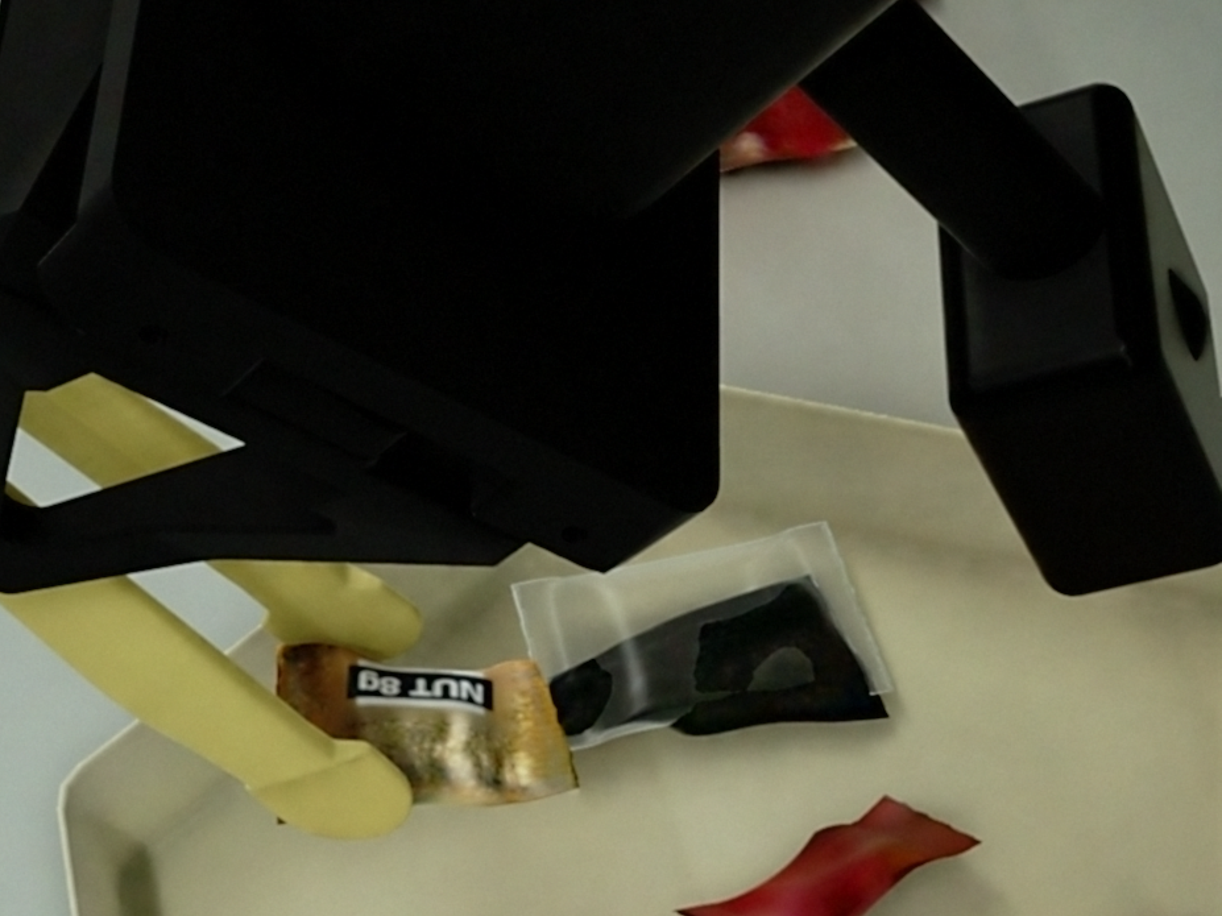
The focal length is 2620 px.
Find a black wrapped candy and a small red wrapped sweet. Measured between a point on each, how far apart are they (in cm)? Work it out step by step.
Black wrapped candy: at (724, 604), depth ≈ 42.4 cm
Small red wrapped sweet: at (803, 902), depth ≈ 39.4 cm
Gap across the image ≈ 4.7 cm
Depth gap = 42.4 - 39.4 = 3.0 cm
Distance = √(gap across the image² + depth gap²) = √(4.7² + 3.0²) = 5.6 cm
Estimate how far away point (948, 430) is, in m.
0.420
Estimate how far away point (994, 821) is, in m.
0.414
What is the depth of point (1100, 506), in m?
0.287
